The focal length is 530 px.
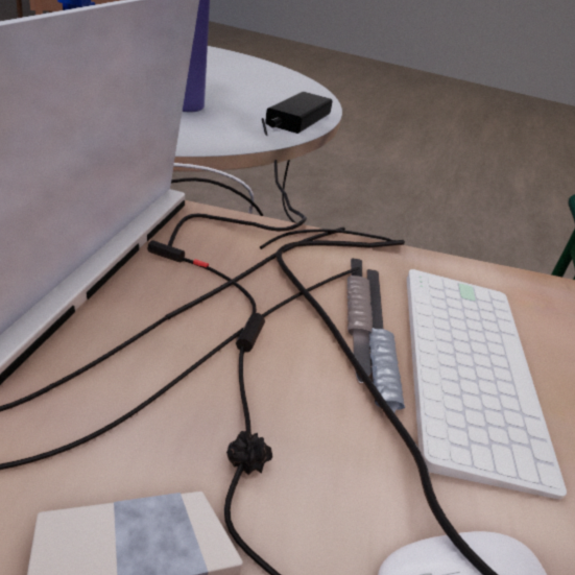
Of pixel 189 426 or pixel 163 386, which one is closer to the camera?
pixel 189 426

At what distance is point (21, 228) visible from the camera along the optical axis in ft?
1.299

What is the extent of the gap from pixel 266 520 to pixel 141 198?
391mm

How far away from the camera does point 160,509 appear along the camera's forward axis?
12.71 inches

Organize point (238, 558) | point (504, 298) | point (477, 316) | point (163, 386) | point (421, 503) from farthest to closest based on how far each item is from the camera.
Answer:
point (504, 298) → point (477, 316) → point (163, 386) → point (421, 503) → point (238, 558)

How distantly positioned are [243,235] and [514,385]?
346mm

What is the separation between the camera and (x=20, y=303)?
1.439 ft

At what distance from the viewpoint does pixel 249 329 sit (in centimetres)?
48.2

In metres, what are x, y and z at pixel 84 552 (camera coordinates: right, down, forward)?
(-0.114, 0.149, 0.296)

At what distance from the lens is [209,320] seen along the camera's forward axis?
508mm

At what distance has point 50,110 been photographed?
372 millimetres

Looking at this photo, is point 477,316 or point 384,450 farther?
point 477,316

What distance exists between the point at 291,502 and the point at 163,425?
0.112m

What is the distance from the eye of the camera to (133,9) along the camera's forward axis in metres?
0.424

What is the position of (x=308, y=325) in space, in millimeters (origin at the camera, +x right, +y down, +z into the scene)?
(21, 37, 525)

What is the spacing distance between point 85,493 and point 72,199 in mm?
239

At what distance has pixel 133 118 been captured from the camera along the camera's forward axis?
50.2 centimetres
